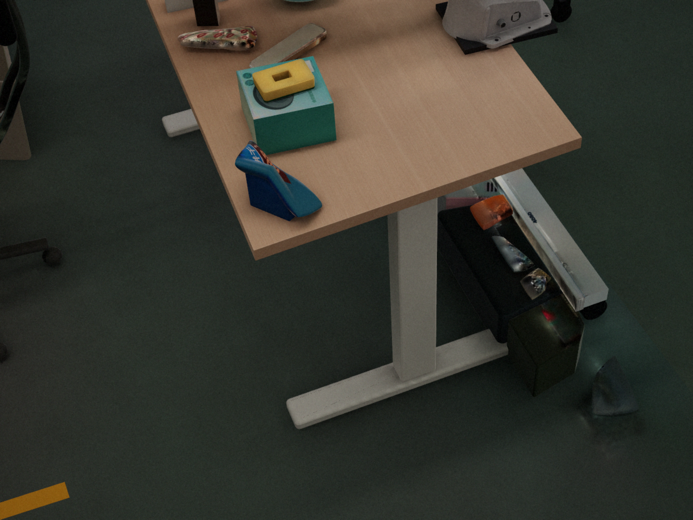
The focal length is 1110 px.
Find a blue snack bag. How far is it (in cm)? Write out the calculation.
Position in the image: (261, 181)
Edges: (236, 159), (303, 216)
Size in pixels = sqrt((303 - 236)**2 + (216 - 159)**2) = 88 px
Real size ~ 15.2 cm
Depth = focal length * real size / size in pixels = 1110 * 15.2 / 88 = 191.7 cm
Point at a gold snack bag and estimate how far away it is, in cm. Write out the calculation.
Position in the image: (240, 36)
Edges: (180, 44), (257, 37)
Size in pixels = sqrt((257 - 180)**2 + (44 - 37)**2) = 77 px
Real size ~ 16.0 cm
Depth = focal length * real size / size in pixels = 1110 * 16.0 / 77 = 230.6 cm
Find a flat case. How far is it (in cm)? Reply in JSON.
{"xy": [281, 53], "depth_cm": 225.6}
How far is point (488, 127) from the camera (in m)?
2.099
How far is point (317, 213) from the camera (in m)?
1.969
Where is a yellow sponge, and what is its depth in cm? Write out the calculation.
Position in the image: (295, 76)
Edges: (257, 88), (311, 72)
Size in pixels = sqrt((311 - 257)**2 + (88 - 72)**2) = 56 px
Real size ~ 10.5 cm
Depth = focal length * real size / size in pixels = 1110 * 10.5 / 56 = 208.1 cm
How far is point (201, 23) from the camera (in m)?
2.362
